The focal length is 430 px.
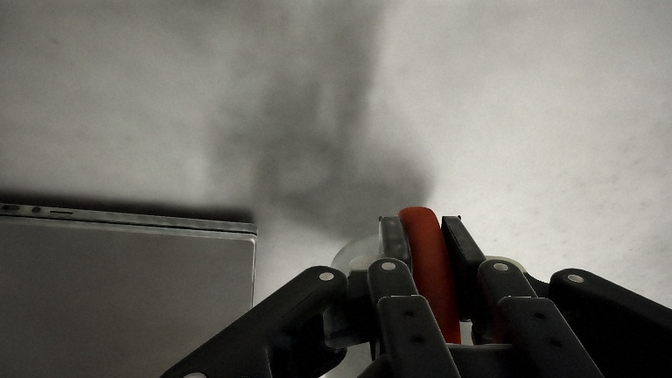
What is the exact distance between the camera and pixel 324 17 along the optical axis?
18.2cm

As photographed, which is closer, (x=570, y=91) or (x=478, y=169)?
(x=570, y=91)

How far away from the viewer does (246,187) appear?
24.9 centimetres

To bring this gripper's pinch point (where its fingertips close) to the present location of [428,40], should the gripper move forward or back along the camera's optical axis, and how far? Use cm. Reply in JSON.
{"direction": "forward", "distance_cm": 2.1}

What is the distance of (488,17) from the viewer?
0.606ft

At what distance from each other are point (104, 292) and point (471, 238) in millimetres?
246

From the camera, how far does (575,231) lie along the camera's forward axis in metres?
0.29

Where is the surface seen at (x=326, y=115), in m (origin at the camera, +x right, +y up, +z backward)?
(-0.005, 0.038, -0.216)

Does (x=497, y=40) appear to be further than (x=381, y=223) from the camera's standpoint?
Yes

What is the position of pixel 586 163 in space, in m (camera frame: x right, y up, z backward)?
(0.146, 0.015, -0.248)

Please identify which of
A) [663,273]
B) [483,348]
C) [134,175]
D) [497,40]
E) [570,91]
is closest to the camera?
[483,348]

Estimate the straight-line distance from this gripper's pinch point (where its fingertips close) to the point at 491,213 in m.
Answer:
0.12

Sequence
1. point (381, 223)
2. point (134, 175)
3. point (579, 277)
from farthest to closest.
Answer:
point (134, 175) → point (381, 223) → point (579, 277)

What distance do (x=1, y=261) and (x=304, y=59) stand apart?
0.719 feet

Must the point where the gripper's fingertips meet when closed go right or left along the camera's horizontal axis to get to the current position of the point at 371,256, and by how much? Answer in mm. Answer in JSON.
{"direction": "left", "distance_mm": 22}

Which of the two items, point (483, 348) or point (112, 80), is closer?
point (483, 348)

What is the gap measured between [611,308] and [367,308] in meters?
0.06

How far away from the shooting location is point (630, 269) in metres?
0.33

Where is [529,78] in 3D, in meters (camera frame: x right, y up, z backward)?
(0.094, 0.054, -0.207)

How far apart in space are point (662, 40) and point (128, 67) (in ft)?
0.81

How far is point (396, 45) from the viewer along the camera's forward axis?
0.629 feet

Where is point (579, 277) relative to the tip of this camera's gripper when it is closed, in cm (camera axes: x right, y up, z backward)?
(3.4, -0.3, 5.3)

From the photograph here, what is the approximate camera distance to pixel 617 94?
21.6 cm

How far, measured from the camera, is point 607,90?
21.4 centimetres

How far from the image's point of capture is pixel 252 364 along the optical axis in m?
0.09

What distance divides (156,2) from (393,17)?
0.10 meters

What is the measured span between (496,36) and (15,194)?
272 millimetres
